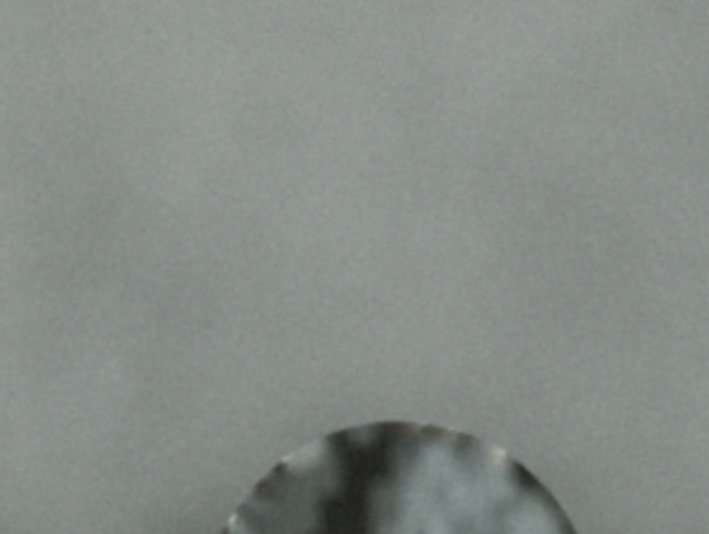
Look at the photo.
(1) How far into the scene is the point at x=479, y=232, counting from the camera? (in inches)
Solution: Roughly 6.6 inches.
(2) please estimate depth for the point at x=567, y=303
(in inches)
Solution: Roughly 6.6 inches.
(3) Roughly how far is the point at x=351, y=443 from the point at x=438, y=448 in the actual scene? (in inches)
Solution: Roughly 0.2 inches.
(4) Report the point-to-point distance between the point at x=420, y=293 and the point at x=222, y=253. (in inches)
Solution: Roughly 0.7 inches.
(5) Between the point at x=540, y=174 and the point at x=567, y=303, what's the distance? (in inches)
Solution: Roughly 0.5 inches.
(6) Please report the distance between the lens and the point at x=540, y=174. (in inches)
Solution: Roughly 6.7 inches.
